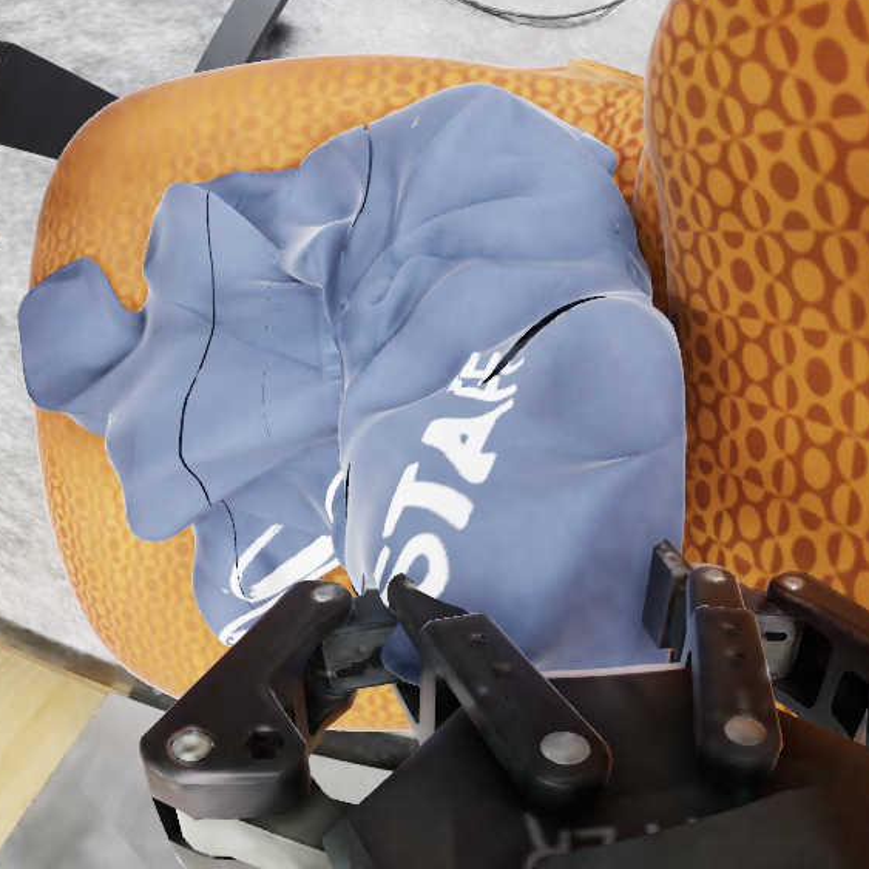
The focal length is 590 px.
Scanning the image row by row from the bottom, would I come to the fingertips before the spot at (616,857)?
no

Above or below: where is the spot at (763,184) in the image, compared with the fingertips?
above

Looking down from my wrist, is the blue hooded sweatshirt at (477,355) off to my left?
yes

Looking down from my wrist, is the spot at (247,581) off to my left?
yes

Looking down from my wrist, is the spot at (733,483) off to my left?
no

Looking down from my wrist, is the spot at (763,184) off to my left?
no

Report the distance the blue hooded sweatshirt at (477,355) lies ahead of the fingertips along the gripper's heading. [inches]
2.3 in

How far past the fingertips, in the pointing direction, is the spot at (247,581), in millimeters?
161 mm

